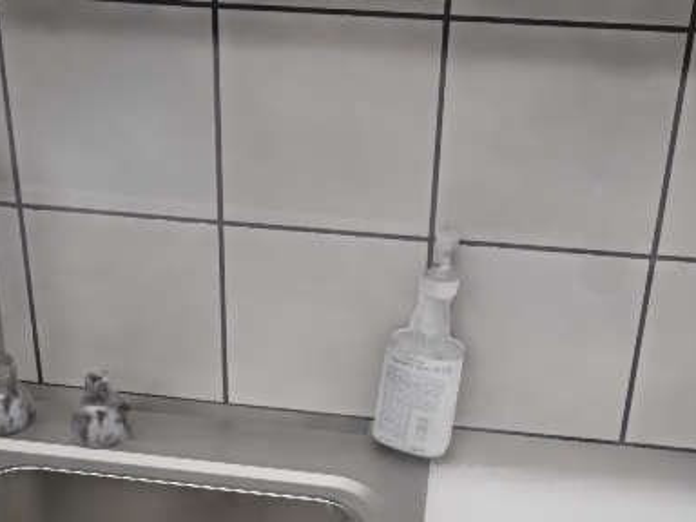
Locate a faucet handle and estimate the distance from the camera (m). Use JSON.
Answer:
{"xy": [98, 381], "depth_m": 0.830}

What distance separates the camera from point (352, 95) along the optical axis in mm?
781

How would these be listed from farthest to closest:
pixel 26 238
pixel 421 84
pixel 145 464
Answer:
1. pixel 26 238
2. pixel 145 464
3. pixel 421 84

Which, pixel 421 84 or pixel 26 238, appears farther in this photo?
pixel 26 238

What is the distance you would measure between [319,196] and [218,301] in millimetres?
154

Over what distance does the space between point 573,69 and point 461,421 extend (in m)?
0.362

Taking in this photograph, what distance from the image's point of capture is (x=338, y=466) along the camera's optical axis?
821 millimetres

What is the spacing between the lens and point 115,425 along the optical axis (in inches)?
32.99

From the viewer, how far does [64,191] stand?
85.9 centimetres

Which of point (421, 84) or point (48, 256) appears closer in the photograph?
point (421, 84)

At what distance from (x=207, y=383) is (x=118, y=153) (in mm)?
252

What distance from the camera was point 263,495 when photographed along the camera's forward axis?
797 millimetres

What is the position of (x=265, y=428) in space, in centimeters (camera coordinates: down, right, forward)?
(16.6, -8.1, 87.6)

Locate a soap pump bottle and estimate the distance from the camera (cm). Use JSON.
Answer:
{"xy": [423, 345], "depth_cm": 80.2}

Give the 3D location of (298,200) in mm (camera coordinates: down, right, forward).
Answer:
(-57, -46, 826)

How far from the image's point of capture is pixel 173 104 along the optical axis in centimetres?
80.9

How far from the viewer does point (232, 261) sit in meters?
0.860

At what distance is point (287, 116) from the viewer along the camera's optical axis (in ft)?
2.616

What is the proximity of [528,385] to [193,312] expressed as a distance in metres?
0.340
